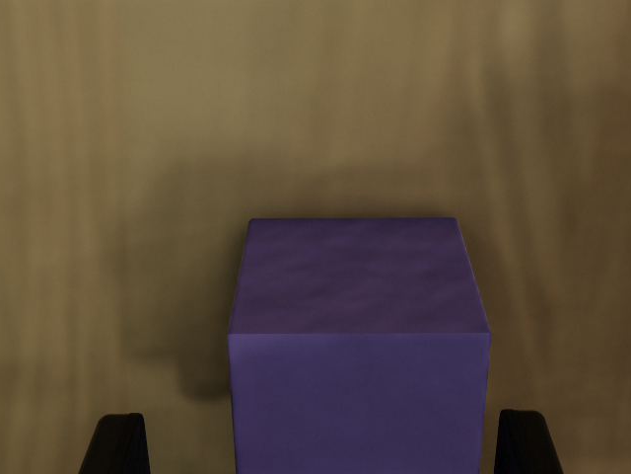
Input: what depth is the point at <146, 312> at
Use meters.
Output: Roughly 0.165 meters from the viewpoint.
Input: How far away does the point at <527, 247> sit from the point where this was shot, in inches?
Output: Estimated at 6.2 inches.
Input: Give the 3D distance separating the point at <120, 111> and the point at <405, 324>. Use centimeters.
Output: Estimated: 6.1 centimeters.
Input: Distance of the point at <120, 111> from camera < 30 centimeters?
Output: Yes
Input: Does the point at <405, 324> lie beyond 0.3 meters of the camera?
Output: No
